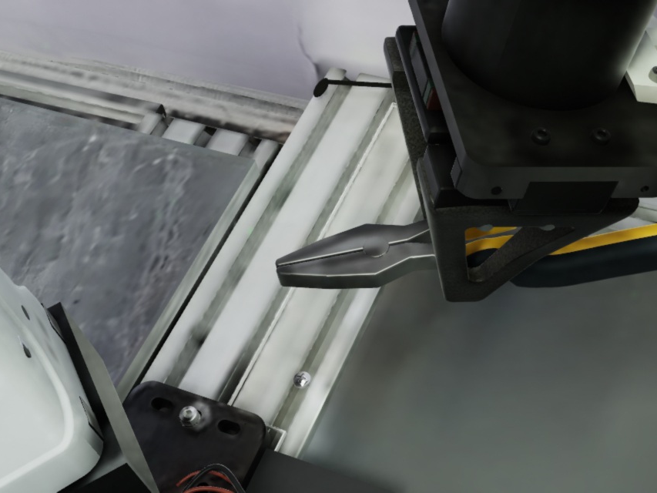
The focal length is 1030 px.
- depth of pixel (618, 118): 30.0 cm
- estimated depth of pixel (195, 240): 53.6 cm
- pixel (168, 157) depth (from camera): 57.6 cm
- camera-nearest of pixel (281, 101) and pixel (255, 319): pixel (255, 319)
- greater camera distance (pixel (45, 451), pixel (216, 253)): pixel (216, 253)
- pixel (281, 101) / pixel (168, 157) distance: 10.4 cm
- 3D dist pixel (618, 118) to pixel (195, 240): 28.4 cm
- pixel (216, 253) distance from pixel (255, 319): 6.2 cm
